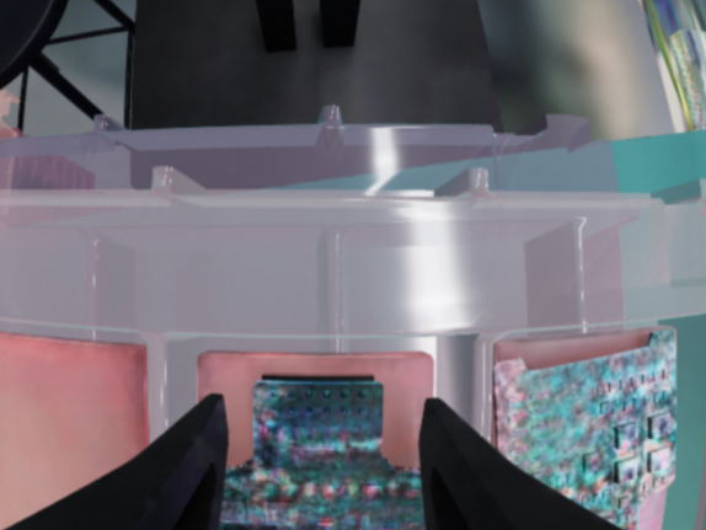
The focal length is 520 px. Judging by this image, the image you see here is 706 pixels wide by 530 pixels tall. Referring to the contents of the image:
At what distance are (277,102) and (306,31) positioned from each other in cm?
13.6

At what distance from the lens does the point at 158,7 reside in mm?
780

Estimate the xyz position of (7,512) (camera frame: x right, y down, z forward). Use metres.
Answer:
(-0.097, 0.075, 0.117)

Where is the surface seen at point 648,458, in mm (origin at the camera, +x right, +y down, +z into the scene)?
(80, 55, 121)

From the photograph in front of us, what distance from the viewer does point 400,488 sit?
0.118 m

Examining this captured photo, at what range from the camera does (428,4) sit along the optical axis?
811mm

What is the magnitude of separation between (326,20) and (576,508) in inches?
29.64

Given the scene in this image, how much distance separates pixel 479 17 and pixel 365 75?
0.236 m

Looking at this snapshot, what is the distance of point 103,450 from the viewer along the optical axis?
4.73 inches

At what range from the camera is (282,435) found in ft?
0.382

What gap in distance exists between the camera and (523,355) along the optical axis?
0.128 meters

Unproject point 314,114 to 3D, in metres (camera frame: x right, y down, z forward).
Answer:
(-0.060, -0.233, 0.787)

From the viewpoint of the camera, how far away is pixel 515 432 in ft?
0.392

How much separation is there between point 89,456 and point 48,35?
60.9 centimetres

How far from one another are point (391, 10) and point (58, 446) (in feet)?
2.785

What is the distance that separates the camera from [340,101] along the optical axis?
791 millimetres

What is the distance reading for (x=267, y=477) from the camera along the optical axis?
4.56 inches
